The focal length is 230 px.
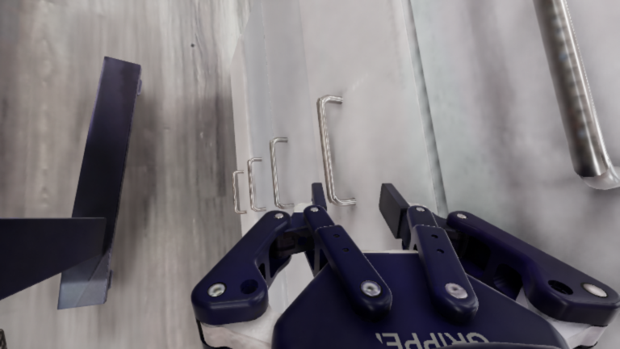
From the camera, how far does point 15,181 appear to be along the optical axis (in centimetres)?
52.3

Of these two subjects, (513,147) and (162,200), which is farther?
(162,200)

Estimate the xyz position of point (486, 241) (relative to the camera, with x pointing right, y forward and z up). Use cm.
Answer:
(7.8, 10.3, -3.0)

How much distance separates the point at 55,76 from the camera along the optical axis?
0.58m

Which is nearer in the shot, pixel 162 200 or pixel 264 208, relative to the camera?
pixel 264 208

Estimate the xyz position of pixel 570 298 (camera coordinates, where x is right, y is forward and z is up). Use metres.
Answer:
(0.081, 0.072, -0.038)

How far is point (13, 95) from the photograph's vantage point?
0.54 m

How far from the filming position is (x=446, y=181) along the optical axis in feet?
0.48

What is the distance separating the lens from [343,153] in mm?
232

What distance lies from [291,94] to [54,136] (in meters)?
0.64

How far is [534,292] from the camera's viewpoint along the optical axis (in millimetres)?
78

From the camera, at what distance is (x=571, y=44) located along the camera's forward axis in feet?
0.25

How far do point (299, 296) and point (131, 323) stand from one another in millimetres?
743

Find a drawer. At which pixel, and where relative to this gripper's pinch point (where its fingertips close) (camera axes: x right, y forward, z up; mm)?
(257, 61), offset (-139, 311, 247)

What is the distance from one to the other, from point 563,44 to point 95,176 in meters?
0.72

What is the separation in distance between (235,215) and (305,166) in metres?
0.50

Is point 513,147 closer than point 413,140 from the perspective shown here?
Yes

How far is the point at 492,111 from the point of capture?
0.12 metres
